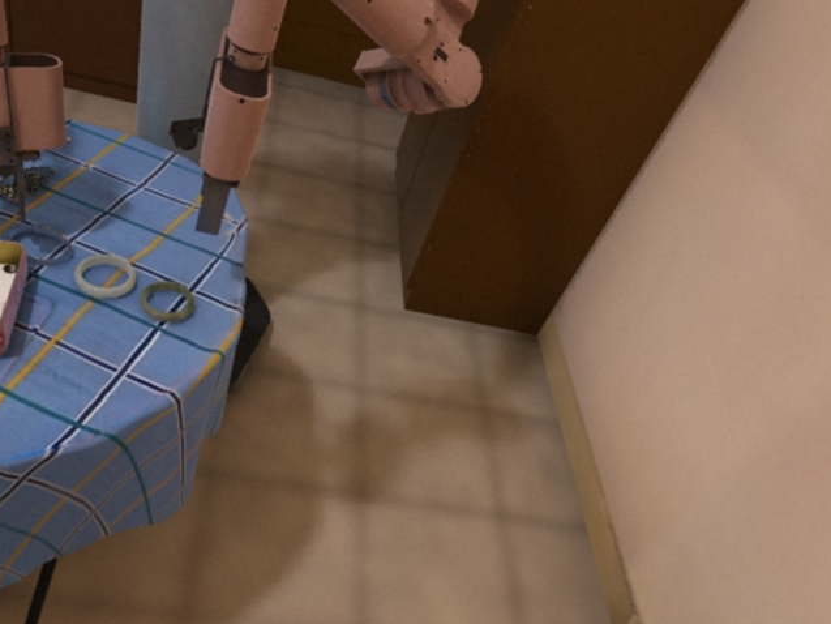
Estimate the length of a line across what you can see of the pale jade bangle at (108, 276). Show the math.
True size ≈ 7.1 cm
Edge pixels: (74, 276), (135, 276)
Size in pixels = 135 − 74 = 61 px
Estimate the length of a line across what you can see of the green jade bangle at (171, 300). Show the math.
True size ≈ 6.5 cm
Edge pixels: (139, 300), (194, 300)
Size in pixels = 194 − 139 = 55 px
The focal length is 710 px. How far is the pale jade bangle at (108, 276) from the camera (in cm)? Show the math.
Distance = focal length × true size ÷ size in pixels = 710 × 7.1 ÷ 61 = 82.6 cm
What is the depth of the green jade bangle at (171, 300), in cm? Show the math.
Distance = focal length × true size ÷ size in pixels = 710 × 6.5 ÷ 55 = 83.9 cm
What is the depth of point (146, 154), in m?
1.103
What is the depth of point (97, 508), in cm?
86.1
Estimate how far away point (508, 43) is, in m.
1.422
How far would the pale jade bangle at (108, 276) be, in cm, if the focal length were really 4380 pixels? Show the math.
Distance = focal length × true size ÷ size in pixels = 4380 × 7.1 ÷ 61 = 509.8 cm
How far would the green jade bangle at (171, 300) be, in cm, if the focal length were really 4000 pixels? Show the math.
Distance = focal length × true size ÷ size in pixels = 4000 × 6.5 ÷ 55 = 472.7 cm
